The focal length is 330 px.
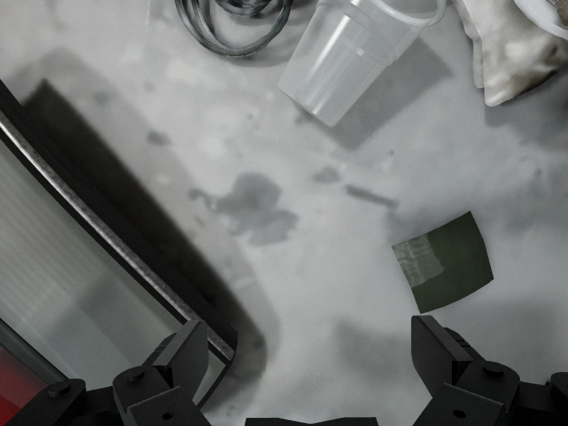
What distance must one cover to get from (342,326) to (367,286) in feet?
0.137

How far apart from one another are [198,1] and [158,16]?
3.4 cm

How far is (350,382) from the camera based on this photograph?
0.990ft

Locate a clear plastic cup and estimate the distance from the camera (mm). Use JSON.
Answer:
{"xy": [319, 66], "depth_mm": 204}

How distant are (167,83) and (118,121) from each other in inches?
1.87

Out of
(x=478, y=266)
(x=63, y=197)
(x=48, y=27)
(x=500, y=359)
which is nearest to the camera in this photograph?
(x=63, y=197)

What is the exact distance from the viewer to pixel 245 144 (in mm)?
262

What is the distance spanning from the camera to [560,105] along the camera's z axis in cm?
27.2

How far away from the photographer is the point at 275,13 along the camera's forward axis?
0.248 m

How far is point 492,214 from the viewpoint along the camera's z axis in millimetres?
283

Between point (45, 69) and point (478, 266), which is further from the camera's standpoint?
point (478, 266)

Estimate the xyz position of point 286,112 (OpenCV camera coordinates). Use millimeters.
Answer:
(2, -78, 260)

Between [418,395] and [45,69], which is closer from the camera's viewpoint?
[45,69]

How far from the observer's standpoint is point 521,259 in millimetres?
292

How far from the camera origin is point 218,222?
271 millimetres

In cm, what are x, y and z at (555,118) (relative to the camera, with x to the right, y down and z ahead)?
(22.4, -7.8, 27.3)

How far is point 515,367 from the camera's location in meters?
0.309

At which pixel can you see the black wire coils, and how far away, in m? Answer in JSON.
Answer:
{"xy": [213, 46], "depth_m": 0.241}

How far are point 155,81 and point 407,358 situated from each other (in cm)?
31.6
